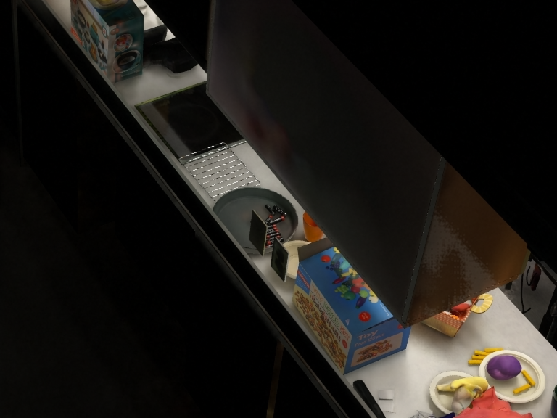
the small white paper seen at (384, 394) distance from the purple toy plum seen at (502, 369): 1.1 ft.
distance from camera to the small white paper seen at (384, 394): 12.3 ft.
Euclidean distance the yellow toy seen at (463, 398) to the spot at pixel (214, 10): 3.9 ft.
the spot at pixel (180, 311) vs the purple toy plum seen at (502, 369) farther: The spot at pixel (180, 311).
foreground pick, the spot at pixel (214, 10) vs the spot at pixel (171, 34): The spot at pixel (214, 10).
